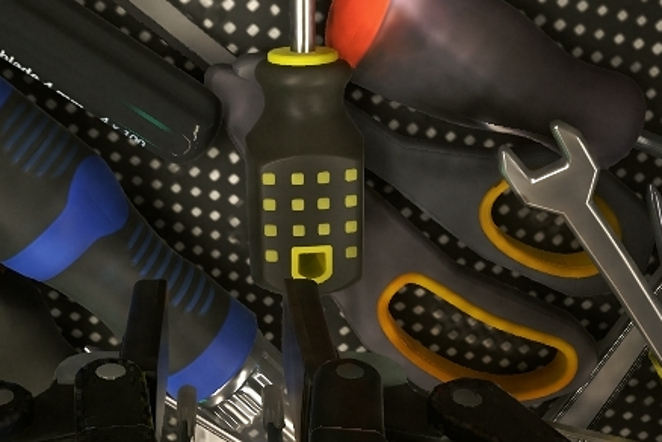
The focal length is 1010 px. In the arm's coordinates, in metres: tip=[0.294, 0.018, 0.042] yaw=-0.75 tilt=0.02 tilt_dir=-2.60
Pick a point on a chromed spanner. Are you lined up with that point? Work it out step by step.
Chromed spanner: at (561, 188)
Going straight down, the gripper lands at: (224, 187)
Gap right in the image ~ 0.084 m
Gap up in the image ~ 0.011 m
Image right, in the arm's axes = (cos(yaw), sin(yaw)) = (cos(-0.75), sin(-0.75)) = (0.732, -0.682)
Image up, in the arm's axes = (-sin(yaw), cos(yaw)) = (0.682, 0.732)
Move = gap right * image right + gap up * image up = 0.084 * (0.732, -0.682) + 0.011 * (0.682, 0.732) = (0.069, -0.049) m
Goal = tip + move = (0.294, 0.018) + (0.069, -0.049) = (0.363, -0.031) m
Distance to move = sqrt(0.069**2 + (-0.049)**2) = 0.085 m
Lined up (within 0.02 m)? 0.085 >= 0.02, so no
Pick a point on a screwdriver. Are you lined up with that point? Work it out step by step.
Screwdriver: at (488, 77)
Going straight down, the gripper lands at: (224, 187)
Gap right in the image ~ 0.063 m
Gap up in the image ~ 0.041 m
Image right, in the arm's axes = (cos(yaw), sin(yaw)) = (cos(-0.75), sin(-0.75)) = (0.732, -0.682)
Image up, in the arm's axes = (-sin(yaw), cos(yaw)) = (0.682, 0.732)
Move = gap right * image right + gap up * image up = 0.063 * (0.732, -0.682) + 0.041 * (0.682, 0.732) = (0.074, -0.013) m
Goal = tip + move = (0.294, 0.018) + (0.074, -0.013) = (0.368, 0.005) m
Distance to move = sqrt(0.074**2 + (-0.013)**2) = 0.075 m
Lined up (within 0.02 m)? 0.075 >= 0.02, so no
